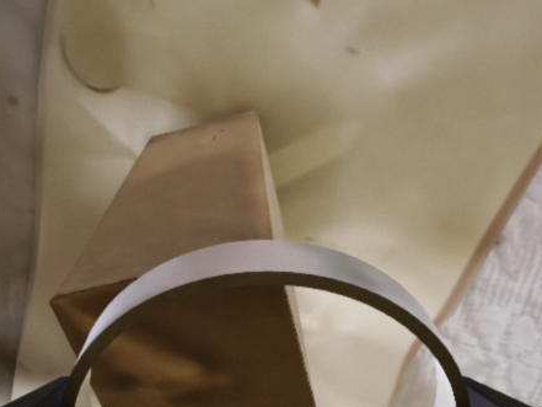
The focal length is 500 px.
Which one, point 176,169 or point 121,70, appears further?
point 121,70

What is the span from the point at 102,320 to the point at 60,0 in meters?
0.226

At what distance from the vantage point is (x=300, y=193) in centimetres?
31.0

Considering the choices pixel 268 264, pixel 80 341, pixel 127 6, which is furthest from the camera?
pixel 127 6

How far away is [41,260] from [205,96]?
15.1cm

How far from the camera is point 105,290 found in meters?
0.131

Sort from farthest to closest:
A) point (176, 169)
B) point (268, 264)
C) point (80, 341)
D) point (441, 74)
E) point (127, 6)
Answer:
point (441, 74) > point (127, 6) > point (176, 169) > point (80, 341) > point (268, 264)

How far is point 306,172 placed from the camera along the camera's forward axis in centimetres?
30.5

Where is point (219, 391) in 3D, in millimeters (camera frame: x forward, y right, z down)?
(147, -15, 56)

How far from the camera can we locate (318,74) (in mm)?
285

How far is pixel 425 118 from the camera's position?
0.297 m

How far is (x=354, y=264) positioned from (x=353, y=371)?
0.300 metres

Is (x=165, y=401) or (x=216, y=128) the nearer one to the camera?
(x=165, y=401)

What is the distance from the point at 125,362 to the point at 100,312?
0.018m

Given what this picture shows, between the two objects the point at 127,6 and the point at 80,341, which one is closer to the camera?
the point at 80,341

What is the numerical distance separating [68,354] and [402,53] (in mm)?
293

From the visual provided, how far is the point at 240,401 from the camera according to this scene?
0.148 meters

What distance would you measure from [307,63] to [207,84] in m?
0.057

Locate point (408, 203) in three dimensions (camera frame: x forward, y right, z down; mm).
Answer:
(317, 85, 0)

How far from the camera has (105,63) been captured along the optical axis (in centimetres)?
27.6

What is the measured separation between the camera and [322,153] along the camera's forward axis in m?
0.301

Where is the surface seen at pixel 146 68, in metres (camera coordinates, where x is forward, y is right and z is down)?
(0.278, -0.068, -0.074)

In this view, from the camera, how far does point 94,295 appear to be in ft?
0.433
